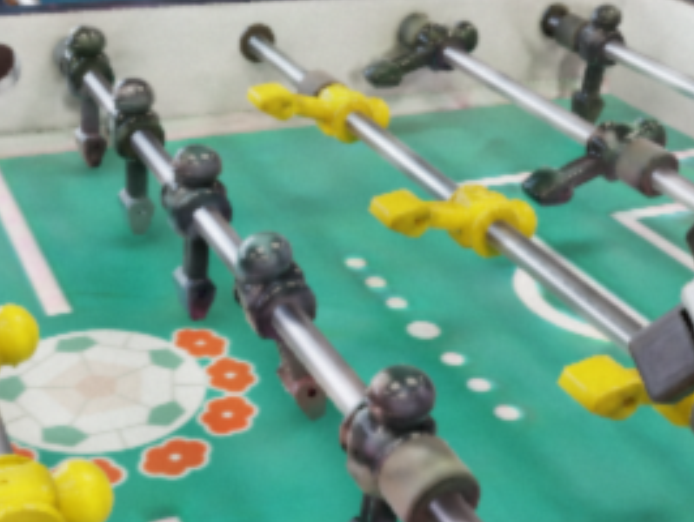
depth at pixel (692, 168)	0.94 m
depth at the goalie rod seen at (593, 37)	0.97 m
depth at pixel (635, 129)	0.74 m
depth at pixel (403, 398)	0.42 m
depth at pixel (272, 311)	0.53 m
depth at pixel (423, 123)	0.99 m
